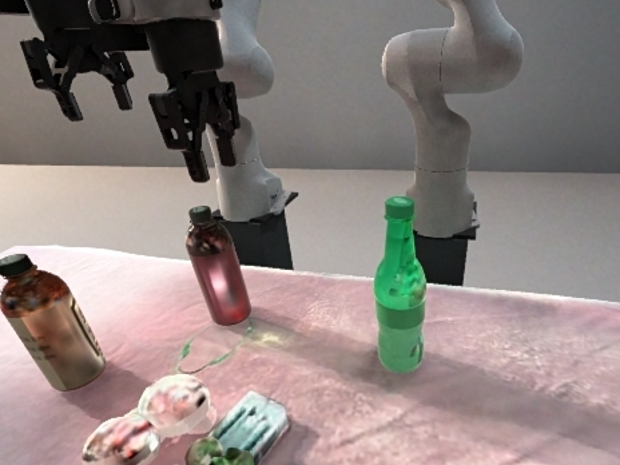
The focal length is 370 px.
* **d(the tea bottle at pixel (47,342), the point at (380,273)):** 40.6 centimetres.
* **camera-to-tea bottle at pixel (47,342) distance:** 47.0 centimetres.
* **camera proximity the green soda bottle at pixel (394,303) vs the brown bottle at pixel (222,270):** The green soda bottle.
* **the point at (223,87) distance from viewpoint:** 51.4 centimetres.
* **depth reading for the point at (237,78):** 81.6 centimetres.
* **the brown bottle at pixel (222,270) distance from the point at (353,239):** 188.9 centimetres.
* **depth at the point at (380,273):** 40.9 centimetres.
